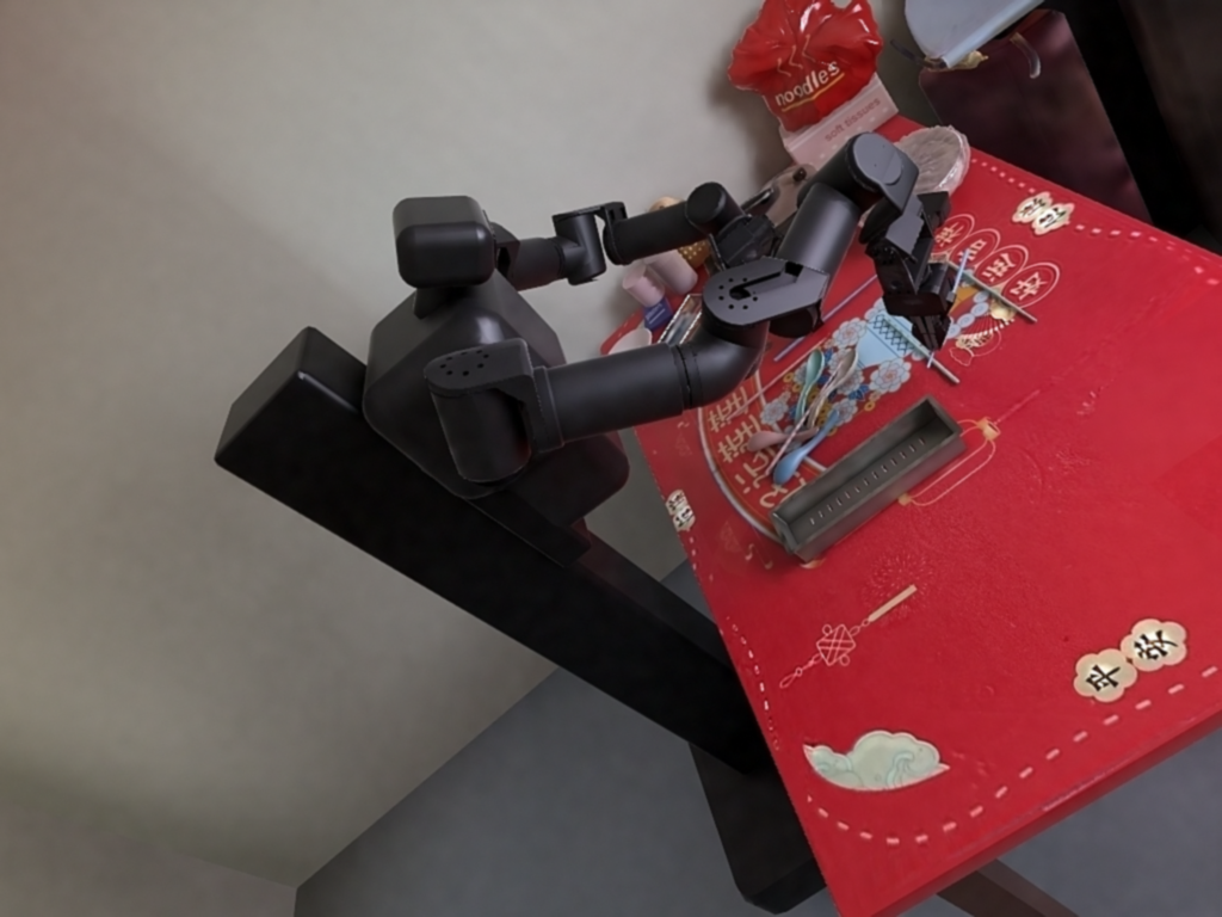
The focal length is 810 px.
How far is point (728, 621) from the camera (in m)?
1.22
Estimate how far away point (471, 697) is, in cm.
258.7
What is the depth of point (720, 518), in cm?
135.9
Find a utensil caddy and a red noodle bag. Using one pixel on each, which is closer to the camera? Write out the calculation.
Utensil caddy: pixel (796, 530), depth: about 122.8 cm
Red noodle bag: pixel (837, 45), depth: about 157.1 cm
Compare the depths: 122.8 < 157.1
Answer: utensil caddy
